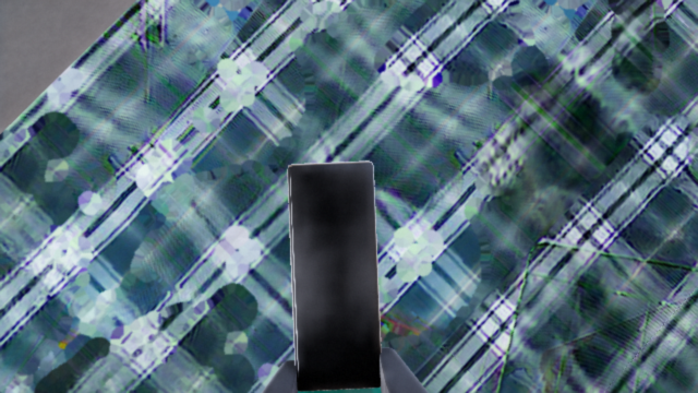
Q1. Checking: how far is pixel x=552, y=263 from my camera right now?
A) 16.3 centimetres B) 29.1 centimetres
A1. A

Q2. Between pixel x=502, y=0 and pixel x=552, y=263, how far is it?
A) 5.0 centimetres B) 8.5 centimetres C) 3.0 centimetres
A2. B

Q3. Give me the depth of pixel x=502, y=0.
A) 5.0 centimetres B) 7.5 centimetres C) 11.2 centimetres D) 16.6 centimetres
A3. D

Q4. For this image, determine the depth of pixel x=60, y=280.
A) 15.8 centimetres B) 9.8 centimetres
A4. A

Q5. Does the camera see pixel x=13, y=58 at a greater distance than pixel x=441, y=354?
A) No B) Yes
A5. B

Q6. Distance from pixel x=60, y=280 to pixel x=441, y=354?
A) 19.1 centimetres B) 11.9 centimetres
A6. B

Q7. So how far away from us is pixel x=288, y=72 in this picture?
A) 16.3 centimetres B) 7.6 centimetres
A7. A

